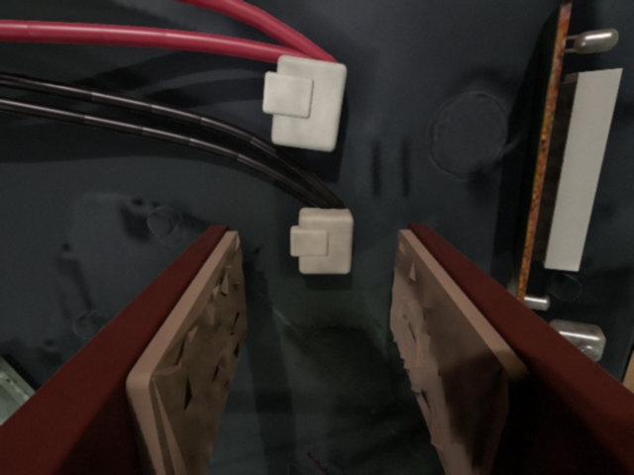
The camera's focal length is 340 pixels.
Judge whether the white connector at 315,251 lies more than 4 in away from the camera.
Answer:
No
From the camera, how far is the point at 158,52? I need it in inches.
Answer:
2.6
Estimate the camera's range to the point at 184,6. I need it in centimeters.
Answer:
6.3
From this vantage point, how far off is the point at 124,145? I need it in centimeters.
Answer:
7.2
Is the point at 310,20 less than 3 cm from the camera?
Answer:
No
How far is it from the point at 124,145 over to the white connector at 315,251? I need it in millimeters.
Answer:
46
